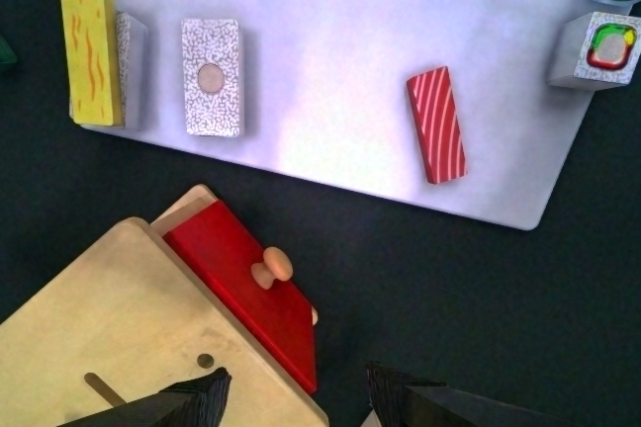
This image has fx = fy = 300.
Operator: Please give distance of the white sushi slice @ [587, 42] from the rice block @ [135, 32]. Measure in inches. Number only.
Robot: 11.0
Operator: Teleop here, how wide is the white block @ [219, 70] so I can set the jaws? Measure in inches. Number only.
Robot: 1.5
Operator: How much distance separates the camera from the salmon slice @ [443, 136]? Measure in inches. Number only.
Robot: 8.1
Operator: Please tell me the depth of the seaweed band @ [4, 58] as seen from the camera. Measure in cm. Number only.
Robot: 21.8
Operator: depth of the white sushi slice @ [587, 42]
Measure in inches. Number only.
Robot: 7.1
